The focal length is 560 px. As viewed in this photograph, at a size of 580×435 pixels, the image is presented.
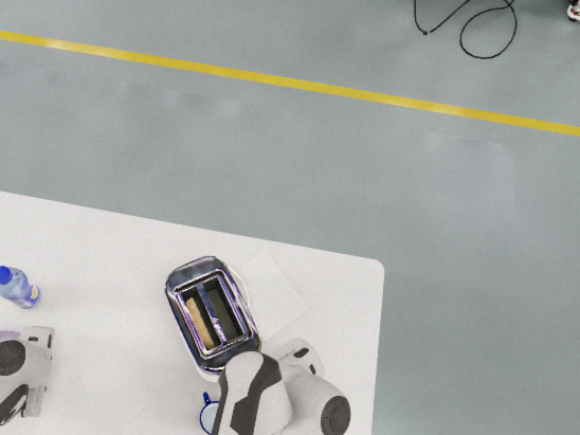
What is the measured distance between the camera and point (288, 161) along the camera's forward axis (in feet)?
7.661

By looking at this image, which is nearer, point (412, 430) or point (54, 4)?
point (412, 430)

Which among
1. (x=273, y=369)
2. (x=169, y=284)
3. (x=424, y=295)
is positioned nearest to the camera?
(x=273, y=369)

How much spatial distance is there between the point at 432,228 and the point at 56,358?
61.18 inches

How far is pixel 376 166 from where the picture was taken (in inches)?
93.93

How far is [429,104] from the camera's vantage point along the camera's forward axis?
8.329 feet

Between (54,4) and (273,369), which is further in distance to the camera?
(54,4)

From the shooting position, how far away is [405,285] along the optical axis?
7.255 ft

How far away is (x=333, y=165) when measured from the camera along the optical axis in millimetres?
2359

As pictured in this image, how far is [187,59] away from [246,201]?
730mm

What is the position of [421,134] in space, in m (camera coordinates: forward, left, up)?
(2.475, -0.541, 0.348)

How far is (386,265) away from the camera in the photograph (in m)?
2.230

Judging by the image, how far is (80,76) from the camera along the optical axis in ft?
7.678

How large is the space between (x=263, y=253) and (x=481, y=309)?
1111 millimetres

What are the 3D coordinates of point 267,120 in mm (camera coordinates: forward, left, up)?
(2394, 104, 416)

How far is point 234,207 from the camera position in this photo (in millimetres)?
2221

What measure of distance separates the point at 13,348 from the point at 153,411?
0.408 metres
